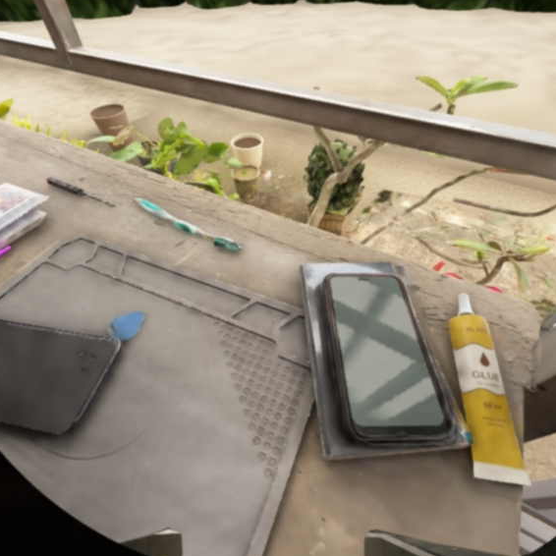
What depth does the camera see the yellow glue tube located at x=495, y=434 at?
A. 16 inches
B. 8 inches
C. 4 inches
B.
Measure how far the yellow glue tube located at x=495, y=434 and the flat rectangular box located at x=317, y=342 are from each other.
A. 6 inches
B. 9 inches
A.
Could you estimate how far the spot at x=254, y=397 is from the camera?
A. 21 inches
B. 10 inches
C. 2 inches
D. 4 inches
B.
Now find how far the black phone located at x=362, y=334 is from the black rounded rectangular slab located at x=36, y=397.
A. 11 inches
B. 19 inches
A.
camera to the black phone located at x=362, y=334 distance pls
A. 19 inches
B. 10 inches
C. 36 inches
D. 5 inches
B.
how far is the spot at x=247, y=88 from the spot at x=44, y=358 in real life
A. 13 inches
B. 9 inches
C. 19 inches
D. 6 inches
A.
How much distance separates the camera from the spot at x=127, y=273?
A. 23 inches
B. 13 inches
B.
